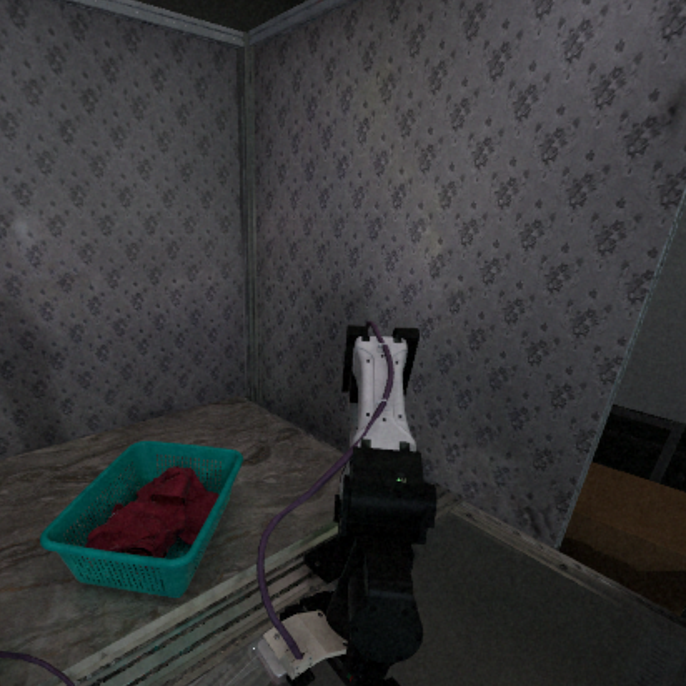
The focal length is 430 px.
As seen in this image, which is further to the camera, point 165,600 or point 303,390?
point 303,390

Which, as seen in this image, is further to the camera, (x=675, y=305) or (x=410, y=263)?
(x=675, y=305)

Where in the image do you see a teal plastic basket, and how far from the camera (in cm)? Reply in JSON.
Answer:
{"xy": [180, 565], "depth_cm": 56.5}

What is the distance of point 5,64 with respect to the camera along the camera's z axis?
0.890 meters

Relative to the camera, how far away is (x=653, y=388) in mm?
1659

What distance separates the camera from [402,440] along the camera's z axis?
430 mm

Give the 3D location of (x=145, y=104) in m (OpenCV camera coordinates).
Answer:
(-0.494, -0.571, 1.104)

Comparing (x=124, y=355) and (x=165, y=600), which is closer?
(x=165, y=600)

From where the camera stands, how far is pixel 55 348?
102.6 cm

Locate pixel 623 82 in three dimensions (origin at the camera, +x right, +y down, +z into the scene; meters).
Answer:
(0.374, -0.346, 0.736)

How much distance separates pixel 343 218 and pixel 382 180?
133mm

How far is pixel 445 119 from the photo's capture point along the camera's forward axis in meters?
0.920

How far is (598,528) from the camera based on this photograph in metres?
0.974

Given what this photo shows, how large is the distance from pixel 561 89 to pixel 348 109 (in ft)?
1.477

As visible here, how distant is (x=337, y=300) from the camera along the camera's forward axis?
1.178 metres

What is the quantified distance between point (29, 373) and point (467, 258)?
3.452 ft

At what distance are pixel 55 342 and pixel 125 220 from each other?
0.362 m

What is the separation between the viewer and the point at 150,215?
3.789 feet
